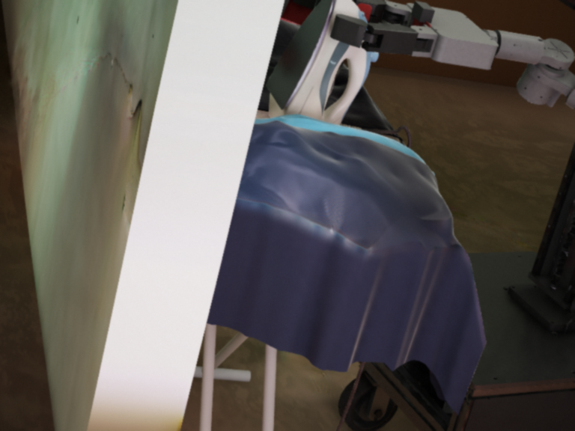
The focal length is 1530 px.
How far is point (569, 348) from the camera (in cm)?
316.6
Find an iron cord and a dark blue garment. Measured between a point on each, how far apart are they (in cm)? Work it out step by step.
Iron cord: pixel (359, 376), depth: about 289.6 cm
Dark blue garment: pixel (406, 287), depth: about 238.2 cm
Difference in the image plane: about 19.8 cm
Depth difference = 289.6 - 238.2 = 51.4 cm
Straight-line distance = sqrt(difference in the image plane^2 + depth difference^2) = sqrt(19.8^2 + 51.4^2) = 55.1 cm
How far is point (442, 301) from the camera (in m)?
2.457
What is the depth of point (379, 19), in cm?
264.5
